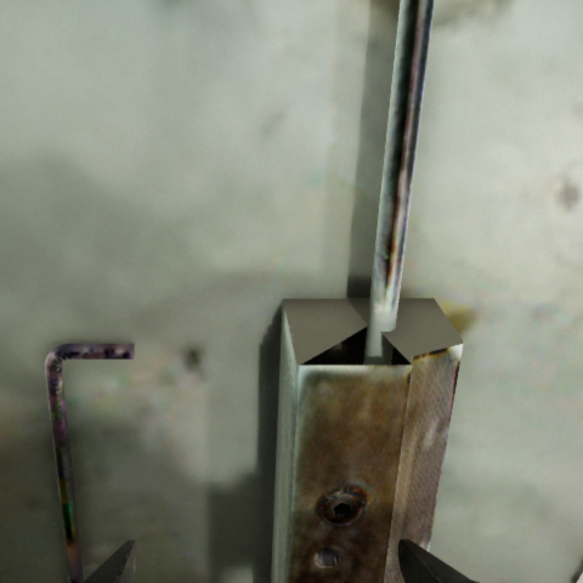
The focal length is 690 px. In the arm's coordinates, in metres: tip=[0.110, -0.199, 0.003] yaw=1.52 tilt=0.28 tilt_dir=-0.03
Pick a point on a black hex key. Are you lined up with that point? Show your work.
Black hex key: at (118, 351)
Going straight down, the gripper lands at: (255, 424)
Error right in the picture ≈ -0.043 m
Error up in the picture ≈ 0.030 m
Picture right, in the arm's axes = (cos(yaw), sin(yaw)) = (cos(1.52), sin(1.52)) = (0.051, 0.999)
Picture up, in the arm's axes = (-sin(yaw), cos(yaw)) = (-0.999, 0.051)
Move = error right × picture right + error up × picture up = -0.043 × (0.051, 0.999) + 0.030 × (-0.999, 0.051) = (-0.032, -0.041) m
Target = tip + move = (0.110, -0.199) + (-0.032, -0.041) = (0.078, -0.240) m
Length of the move = √((-0.032)² + (-0.041)²) = 0.052 m
Lined up (within 0.02 m)? 0.052 ≥ 0.02, so no
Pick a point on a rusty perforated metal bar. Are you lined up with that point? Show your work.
Rusty perforated metal bar: at (329, 452)
Going straight down, the gripper lands at: (255, 424)
Error right in the picture ≈ 0.017 m
Error up in the picture ≈ 0.019 m, ignoring height (the point only appears below the landing spot because of the viewpoint)
Picture right, in the arm's axes = (cos(yaw), sin(yaw)) = (cos(1.52), sin(1.52)) = (0.051, 0.999)
Picture up, in the arm's axes = (-sin(yaw), cos(yaw)) = (-0.999, 0.051)
Move = error right × picture right + error up × picture up = 0.017 × (0.051, 0.999) + 0.019 × (-0.999, 0.051) = (-0.018, 0.018) m
Target = tip + move = (0.110, -0.199) + (-0.018, 0.018) = (0.092, -0.181) m
Length of the move = √((-0.018)² + 0.018²) = 0.025 m
Lined up (within 0.02 m)? 0.025 ≥ 0.02, so no
